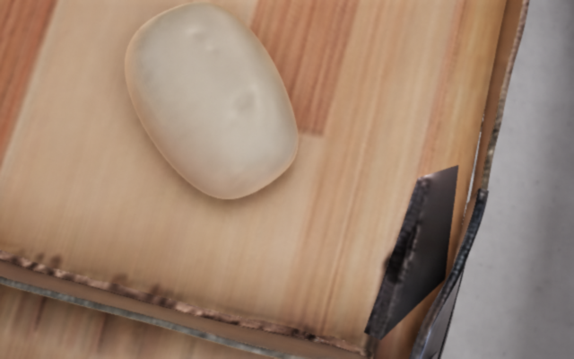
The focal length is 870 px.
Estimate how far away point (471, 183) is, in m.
0.805
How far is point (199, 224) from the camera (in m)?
0.252
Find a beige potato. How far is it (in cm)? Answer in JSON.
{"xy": [189, 101], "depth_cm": 22.1}
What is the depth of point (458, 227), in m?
0.254
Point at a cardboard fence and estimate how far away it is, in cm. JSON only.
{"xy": [207, 329], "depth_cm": 22.7}
